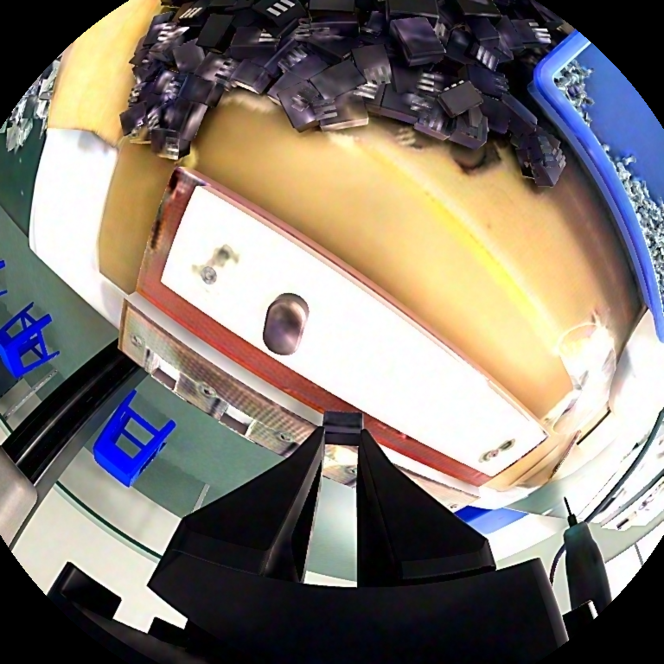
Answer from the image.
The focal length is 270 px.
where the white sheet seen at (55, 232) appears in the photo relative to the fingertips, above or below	above
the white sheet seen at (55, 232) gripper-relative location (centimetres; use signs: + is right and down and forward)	-20, -11, 2
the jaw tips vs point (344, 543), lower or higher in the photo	higher
